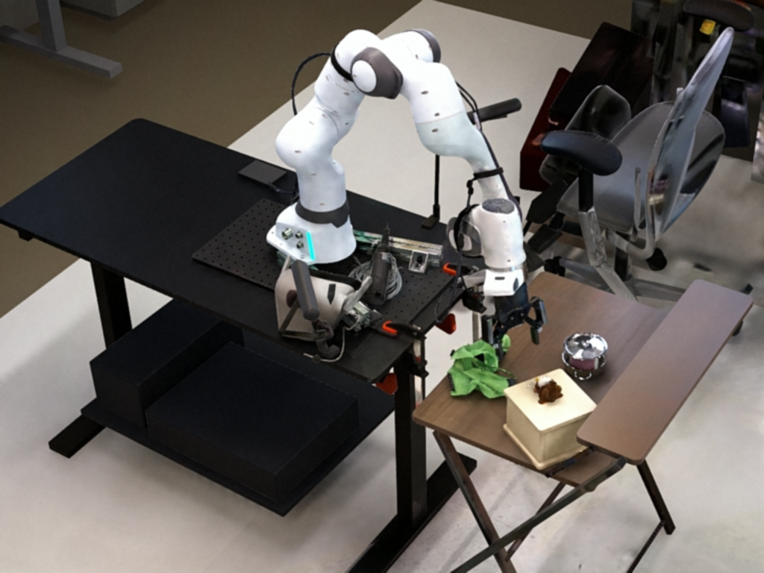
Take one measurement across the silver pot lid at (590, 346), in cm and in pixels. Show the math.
Real size ≈ 9.9 cm
Edges: (563, 346), (607, 346)
Size in pixels = 607 − 563 = 44 px
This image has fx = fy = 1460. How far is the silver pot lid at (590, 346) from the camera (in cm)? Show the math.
Distance = focal length × real size / size in pixels = 1460 × 9.9 / 44 = 328.5 cm
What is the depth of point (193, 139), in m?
4.07
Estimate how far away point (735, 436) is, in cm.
416.3
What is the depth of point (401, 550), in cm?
384.6
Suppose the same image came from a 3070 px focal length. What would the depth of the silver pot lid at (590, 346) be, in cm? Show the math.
Distance = focal length × real size / size in pixels = 3070 × 9.9 / 44 = 690.8 cm
